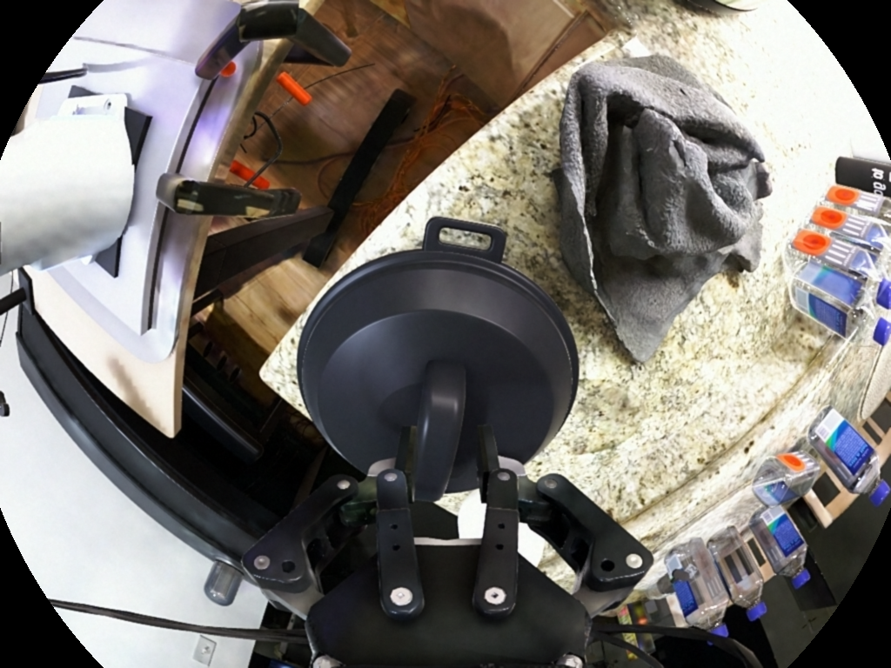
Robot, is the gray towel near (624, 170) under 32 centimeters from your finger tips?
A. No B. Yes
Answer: B
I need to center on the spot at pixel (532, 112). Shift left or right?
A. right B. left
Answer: A
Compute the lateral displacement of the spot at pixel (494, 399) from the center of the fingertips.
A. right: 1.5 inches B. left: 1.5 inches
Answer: A
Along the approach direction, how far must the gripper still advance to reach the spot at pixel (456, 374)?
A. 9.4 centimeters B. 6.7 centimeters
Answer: B
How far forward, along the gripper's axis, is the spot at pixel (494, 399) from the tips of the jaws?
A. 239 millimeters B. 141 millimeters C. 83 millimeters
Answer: C
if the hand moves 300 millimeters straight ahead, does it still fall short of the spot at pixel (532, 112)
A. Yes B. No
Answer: B
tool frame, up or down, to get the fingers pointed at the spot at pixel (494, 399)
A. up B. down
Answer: B
